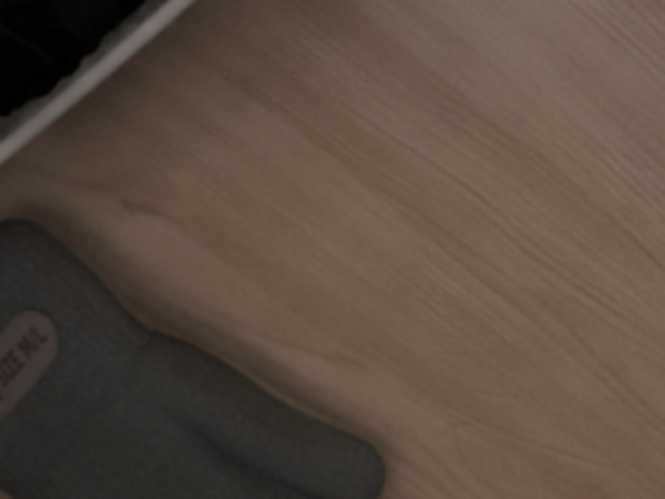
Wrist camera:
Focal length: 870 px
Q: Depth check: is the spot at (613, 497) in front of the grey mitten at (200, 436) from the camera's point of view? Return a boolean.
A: false
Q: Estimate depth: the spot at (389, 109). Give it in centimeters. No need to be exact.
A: Around 31 cm.
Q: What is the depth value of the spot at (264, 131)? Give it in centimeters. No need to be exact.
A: Somewhere near 31 cm.
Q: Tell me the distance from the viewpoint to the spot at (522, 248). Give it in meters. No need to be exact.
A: About 0.33 m.
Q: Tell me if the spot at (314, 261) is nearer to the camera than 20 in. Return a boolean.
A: true
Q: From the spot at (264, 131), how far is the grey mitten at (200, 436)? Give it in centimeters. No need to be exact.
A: That's roughly 11 cm.
